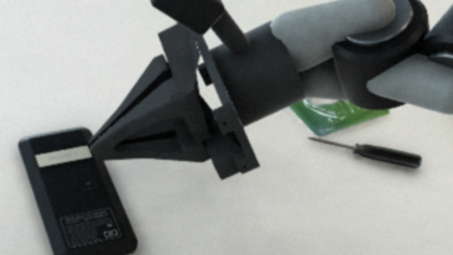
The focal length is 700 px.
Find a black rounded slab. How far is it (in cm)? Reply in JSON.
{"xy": [78, 227], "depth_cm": 48.1}
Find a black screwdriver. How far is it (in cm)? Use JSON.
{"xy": [400, 155], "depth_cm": 55.5}
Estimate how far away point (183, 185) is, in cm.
53.1
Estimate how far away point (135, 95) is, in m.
0.47
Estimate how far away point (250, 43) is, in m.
0.45
